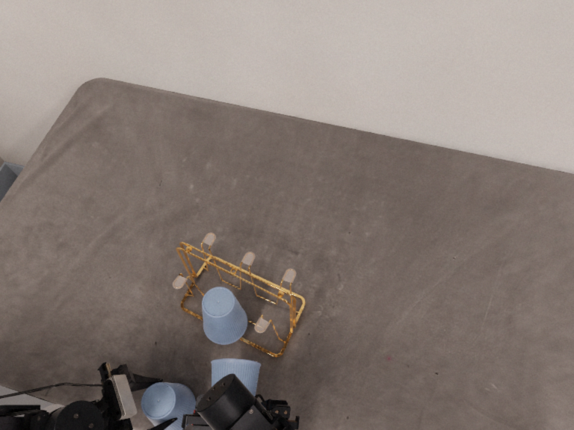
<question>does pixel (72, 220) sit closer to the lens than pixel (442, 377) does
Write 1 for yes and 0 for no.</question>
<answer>0</answer>
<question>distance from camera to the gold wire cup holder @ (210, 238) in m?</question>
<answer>0.830</answer>
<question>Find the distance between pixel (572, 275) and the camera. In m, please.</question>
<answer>0.928</answer>
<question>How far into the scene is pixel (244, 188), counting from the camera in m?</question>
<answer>1.051</answer>
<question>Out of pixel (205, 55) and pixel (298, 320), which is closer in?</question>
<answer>pixel (298, 320)</answer>
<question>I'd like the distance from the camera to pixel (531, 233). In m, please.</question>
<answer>0.975</answer>
